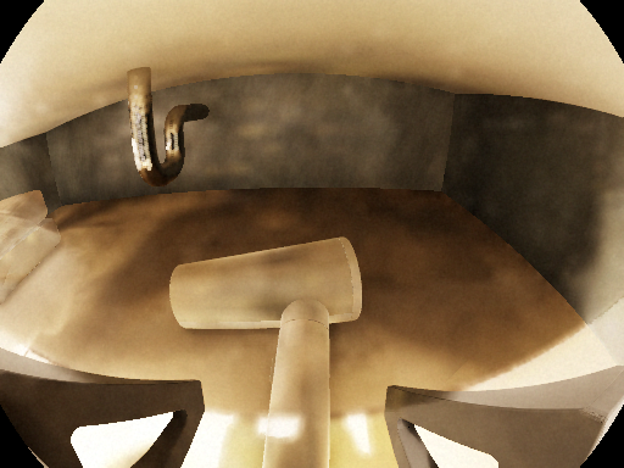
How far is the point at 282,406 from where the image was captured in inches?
4.20

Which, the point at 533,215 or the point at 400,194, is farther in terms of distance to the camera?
the point at 400,194

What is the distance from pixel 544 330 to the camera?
16.7 cm

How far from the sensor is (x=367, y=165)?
1.719ft

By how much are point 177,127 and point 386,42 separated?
0.323m

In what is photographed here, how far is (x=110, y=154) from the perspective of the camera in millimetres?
455

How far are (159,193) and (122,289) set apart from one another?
0.372 metres

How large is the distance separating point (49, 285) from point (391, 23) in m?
0.516

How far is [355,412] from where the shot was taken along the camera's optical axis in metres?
0.134

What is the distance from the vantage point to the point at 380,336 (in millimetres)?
193

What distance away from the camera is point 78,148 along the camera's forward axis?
1.405 feet

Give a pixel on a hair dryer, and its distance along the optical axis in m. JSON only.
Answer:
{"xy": [300, 388], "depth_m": 0.114}

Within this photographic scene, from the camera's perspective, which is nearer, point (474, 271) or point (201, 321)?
point (201, 321)

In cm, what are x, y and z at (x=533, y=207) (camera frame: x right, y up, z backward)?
(34.5, 4.1, -27.0)

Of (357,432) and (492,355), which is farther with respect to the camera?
(492,355)

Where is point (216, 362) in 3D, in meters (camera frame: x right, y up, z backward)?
(-0.076, -0.102, -0.166)

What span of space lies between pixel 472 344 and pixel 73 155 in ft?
3.031

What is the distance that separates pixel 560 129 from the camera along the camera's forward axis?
0.632 ft
